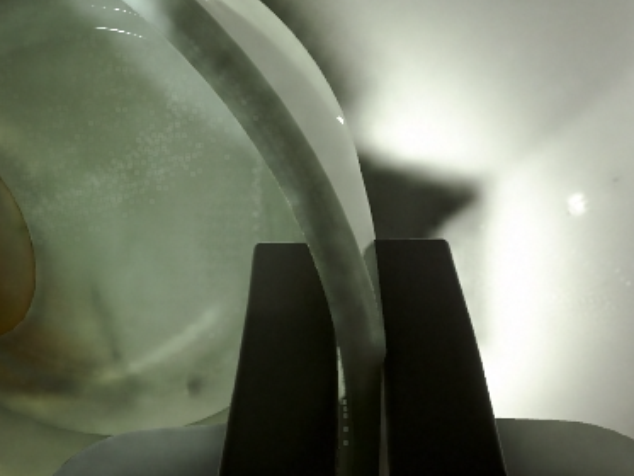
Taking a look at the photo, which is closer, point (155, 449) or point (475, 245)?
point (155, 449)

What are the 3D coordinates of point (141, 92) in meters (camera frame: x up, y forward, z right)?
(0.020, 0.133, -0.024)

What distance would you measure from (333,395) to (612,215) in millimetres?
86

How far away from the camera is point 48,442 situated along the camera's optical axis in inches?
5.69

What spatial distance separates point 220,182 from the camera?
135 millimetres

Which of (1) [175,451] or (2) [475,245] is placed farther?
(2) [475,245]

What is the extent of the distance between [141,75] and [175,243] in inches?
0.94

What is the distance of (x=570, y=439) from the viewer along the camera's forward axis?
0.066 m

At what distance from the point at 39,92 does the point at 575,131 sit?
7.5 centimetres

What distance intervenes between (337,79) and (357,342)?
7.8cm

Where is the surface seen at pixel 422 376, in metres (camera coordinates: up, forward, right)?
(-0.010, 0.069, 0.007)

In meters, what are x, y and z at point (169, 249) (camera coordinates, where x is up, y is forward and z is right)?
(-0.002, 0.139, -0.021)

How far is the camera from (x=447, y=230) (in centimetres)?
14.6

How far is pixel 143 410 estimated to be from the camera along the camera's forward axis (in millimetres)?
145

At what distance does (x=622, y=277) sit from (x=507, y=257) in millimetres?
17

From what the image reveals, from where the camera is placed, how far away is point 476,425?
0.209 ft

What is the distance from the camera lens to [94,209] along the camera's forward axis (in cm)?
13.9

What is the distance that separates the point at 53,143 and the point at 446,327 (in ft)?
0.262

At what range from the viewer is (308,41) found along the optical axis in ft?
0.463

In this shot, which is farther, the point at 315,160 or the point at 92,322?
the point at 92,322

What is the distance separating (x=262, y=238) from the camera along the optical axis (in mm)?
137
